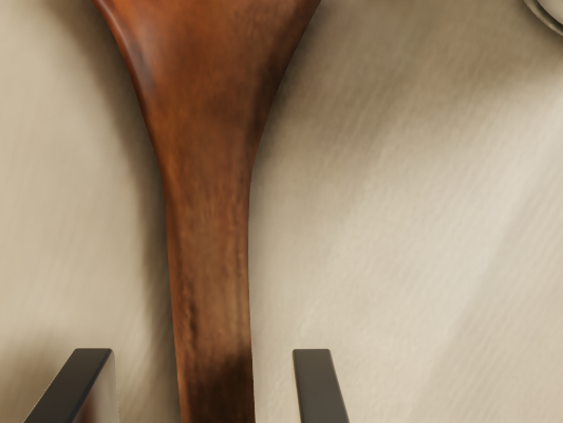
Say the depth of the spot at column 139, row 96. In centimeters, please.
10.9 centimeters
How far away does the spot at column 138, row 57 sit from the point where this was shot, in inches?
4.2 inches
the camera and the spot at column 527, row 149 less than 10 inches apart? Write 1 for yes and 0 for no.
1
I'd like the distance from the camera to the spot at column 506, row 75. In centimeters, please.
12.3 centimeters
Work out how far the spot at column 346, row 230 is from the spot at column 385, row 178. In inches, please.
0.5 inches
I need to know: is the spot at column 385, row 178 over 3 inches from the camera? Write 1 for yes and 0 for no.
1
